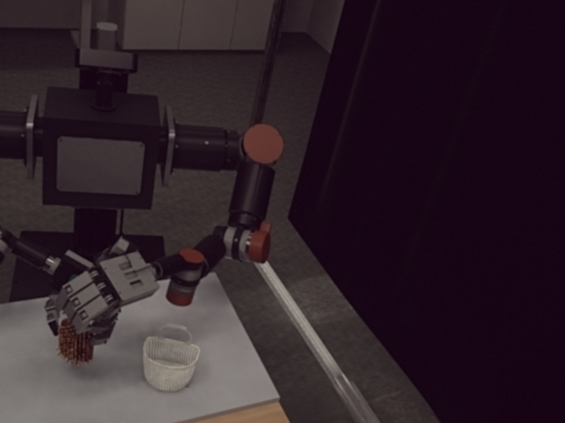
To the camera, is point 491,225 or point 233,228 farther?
point 491,225

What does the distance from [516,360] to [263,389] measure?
0.923m

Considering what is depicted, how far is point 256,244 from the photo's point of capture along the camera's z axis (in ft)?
6.078

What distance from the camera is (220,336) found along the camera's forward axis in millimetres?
1917

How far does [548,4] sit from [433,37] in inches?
20.26

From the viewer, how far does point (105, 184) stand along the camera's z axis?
6.257ft

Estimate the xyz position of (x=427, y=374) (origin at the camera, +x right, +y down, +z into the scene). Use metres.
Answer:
(0.559, 0.630, 2.667)

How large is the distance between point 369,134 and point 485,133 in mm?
645

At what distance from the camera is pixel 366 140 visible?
9.255ft

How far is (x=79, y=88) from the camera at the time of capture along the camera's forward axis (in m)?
1.995

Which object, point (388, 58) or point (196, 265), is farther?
point (388, 58)

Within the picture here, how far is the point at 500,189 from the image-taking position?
7.316 feet

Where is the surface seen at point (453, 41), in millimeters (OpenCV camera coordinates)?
(580, -579, 2350)

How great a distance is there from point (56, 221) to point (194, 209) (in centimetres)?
66.8

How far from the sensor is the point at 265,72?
2.898 meters

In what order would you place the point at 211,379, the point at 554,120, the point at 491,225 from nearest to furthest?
the point at 211,379, the point at 554,120, the point at 491,225

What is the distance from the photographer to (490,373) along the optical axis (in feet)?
7.776
